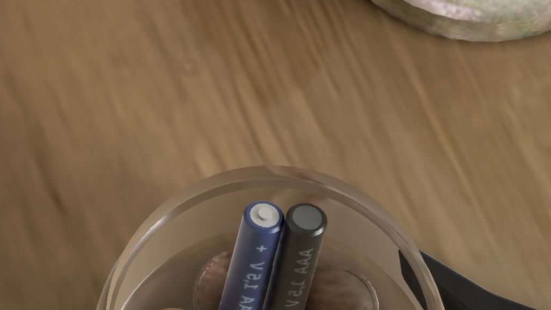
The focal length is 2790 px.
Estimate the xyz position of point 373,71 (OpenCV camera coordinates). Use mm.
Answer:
(26, -22, 742)

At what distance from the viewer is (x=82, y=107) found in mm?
737

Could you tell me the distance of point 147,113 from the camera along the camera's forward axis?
2.417ft

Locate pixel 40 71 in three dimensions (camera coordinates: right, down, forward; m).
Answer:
(-0.062, -0.022, 0.741)

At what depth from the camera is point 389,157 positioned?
28.85 inches

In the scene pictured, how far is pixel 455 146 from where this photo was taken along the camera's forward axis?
2.408ft

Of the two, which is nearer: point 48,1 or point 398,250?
point 398,250

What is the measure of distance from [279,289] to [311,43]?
84 millimetres

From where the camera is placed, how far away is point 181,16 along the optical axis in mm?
747

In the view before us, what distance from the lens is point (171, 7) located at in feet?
2.45

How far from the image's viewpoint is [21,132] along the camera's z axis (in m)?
0.73

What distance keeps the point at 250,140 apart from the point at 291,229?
0.07m

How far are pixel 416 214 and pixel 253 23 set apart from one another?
6.9 centimetres

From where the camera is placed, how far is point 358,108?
2.421ft

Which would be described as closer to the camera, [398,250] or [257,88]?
[398,250]

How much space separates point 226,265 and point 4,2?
0.10 meters
